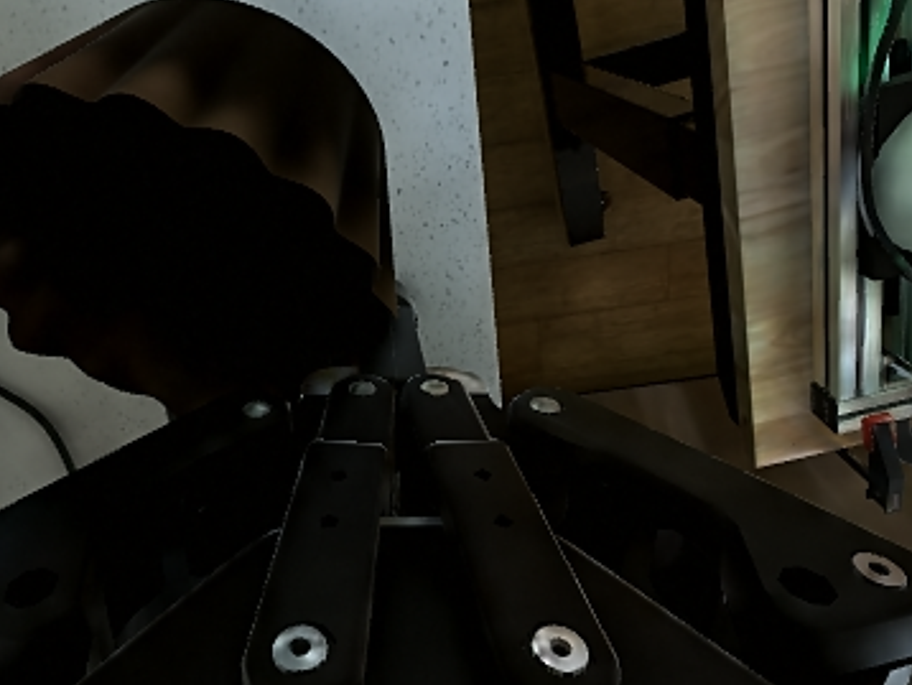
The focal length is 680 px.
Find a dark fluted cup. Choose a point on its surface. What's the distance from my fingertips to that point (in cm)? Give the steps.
Where the fingertips would meet: at (385, 343), depth ≈ 16.8 cm
Dark fluted cup: at (100, 164), depth ≈ 21.9 cm
Ahead = object depth - fingertip depth = 21.9 - 16.8 = 5.1 cm
Right of the fingertips ≈ -8.9 cm
Down from the fingertips ≈ -5.2 cm
Straight-line distance = √(ahead² + right² + down²) = √(5.1² + (-8.9)² + (-5.2)²) = 11.5 cm
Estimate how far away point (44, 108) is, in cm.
18.8
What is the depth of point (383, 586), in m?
0.083
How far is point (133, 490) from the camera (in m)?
0.096
